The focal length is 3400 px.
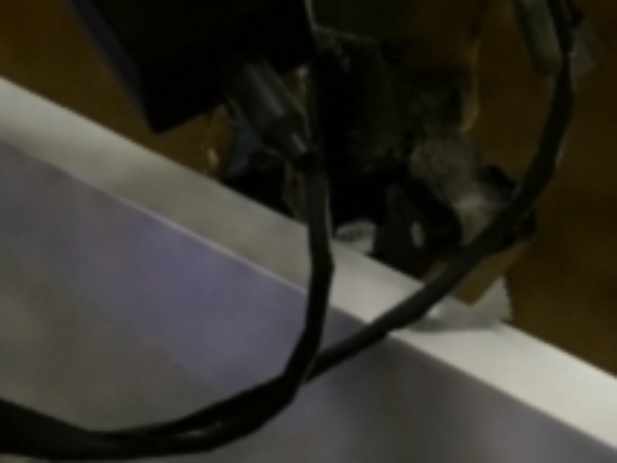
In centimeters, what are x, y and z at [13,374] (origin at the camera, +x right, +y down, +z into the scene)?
(-6.8, 3.3, 78.4)

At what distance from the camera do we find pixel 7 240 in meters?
0.77

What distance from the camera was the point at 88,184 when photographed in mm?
738

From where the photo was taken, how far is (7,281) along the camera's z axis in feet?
2.54

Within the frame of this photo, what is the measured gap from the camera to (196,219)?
2.373 feet

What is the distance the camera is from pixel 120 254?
2.424ft

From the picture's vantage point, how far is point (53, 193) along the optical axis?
2.455 feet

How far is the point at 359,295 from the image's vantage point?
2.285 ft

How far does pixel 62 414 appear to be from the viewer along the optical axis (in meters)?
0.78

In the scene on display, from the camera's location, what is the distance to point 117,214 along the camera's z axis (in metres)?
0.73
